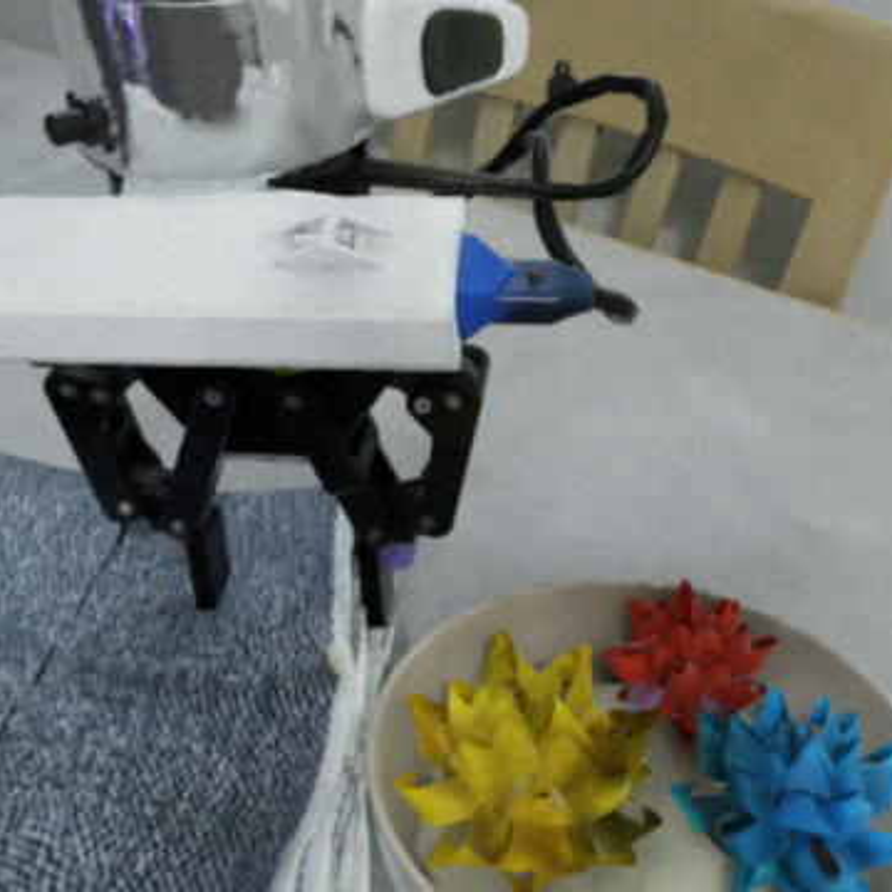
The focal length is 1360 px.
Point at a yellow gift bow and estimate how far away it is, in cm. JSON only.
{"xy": [561, 811], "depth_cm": 33.6}
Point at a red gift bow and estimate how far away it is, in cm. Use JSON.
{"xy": [662, 670], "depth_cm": 39.2}
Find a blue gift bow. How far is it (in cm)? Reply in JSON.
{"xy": [804, 826], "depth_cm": 32.6}
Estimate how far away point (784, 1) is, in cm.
78.2
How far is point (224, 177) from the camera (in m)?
0.35
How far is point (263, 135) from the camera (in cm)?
34.6
